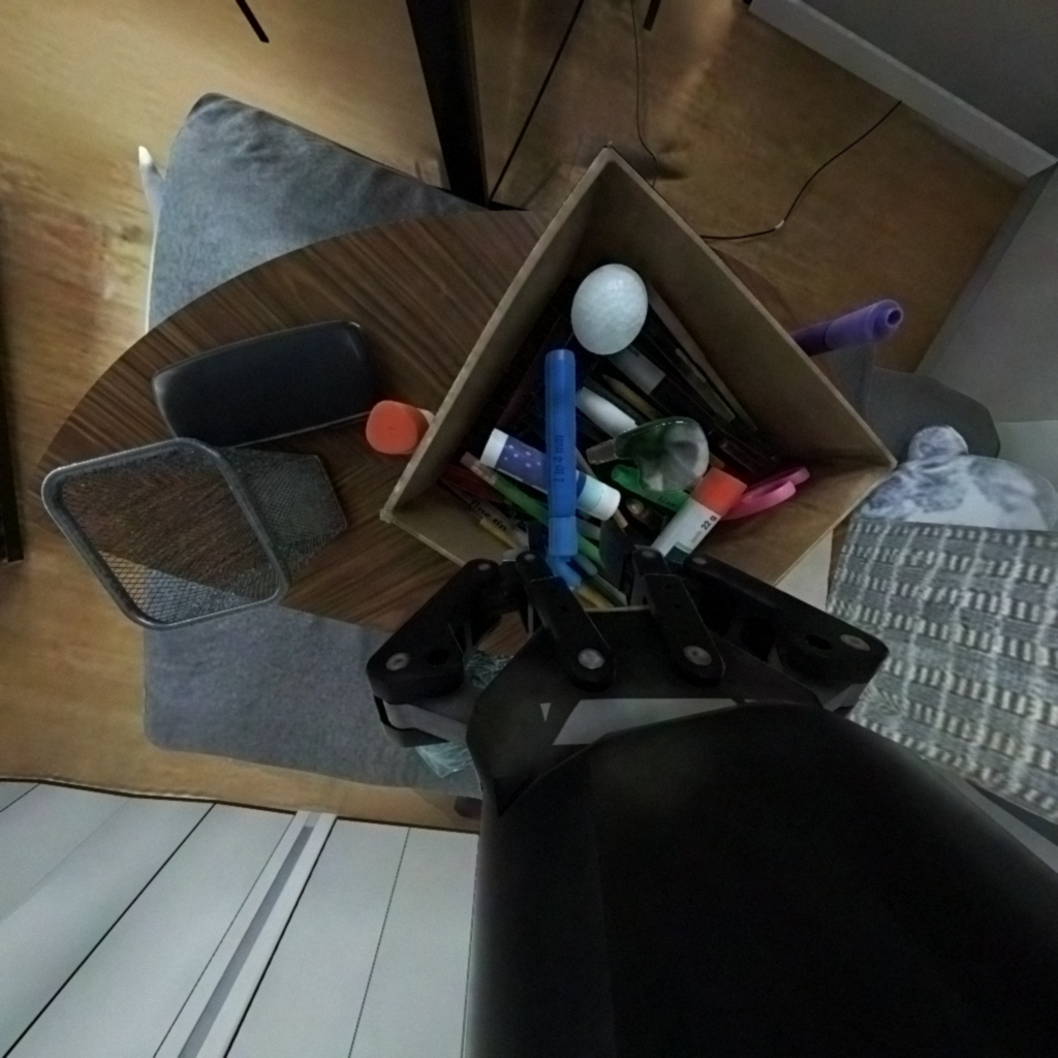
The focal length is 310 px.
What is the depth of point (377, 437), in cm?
16.1
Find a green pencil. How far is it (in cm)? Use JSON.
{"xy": [496, 480], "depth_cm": 20.4}
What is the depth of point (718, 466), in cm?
23.4
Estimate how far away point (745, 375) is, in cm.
19.6
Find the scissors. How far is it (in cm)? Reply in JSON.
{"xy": [751, 495], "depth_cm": 22.4}
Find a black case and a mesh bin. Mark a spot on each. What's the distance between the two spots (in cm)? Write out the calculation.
Black case: pixel (271, 397), depth ≈ 21.4 cm
Mesh bin: pixel (254, 485), depth ≈ 26.4 cm
Difference across the image ≈ 7.8 cm
Depth difference = 26.4 − 21.4 = 5.0 cm
Total distance = √(difference across the image² + depth difference²) = √(7.8² + 5.0²) = 9.3 cm
